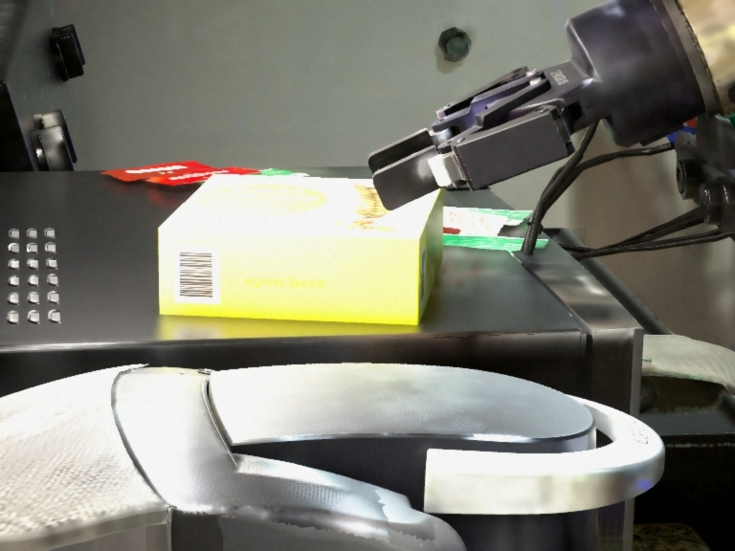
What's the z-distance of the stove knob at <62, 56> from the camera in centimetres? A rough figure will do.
215
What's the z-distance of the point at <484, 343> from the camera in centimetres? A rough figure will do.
108
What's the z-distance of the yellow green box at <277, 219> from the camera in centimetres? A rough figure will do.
112
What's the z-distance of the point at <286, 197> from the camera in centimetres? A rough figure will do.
118
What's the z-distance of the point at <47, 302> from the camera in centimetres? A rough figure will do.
113
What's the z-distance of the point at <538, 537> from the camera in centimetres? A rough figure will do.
87
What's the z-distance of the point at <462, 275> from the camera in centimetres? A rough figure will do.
121
